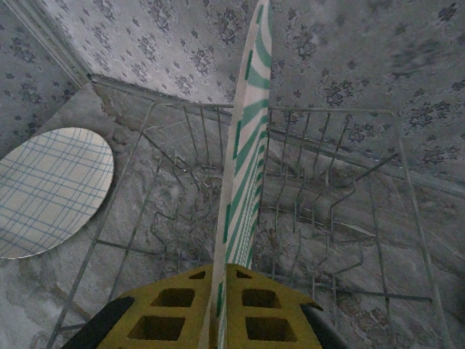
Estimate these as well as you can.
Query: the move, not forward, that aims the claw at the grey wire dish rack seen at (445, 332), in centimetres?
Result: Right by 16.5 centimeters; down by 9.7 centimeters
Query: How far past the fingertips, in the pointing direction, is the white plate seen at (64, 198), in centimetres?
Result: 26.3 centimeters
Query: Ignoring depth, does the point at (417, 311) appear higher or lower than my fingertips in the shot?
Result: Lower
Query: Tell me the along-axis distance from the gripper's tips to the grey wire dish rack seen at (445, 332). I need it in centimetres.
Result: 4.2 centimeters
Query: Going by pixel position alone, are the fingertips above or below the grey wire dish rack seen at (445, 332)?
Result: Above
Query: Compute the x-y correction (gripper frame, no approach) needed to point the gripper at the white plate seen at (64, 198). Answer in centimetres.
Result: Left by 29.7 centimeters; down by 10.0 centimeters
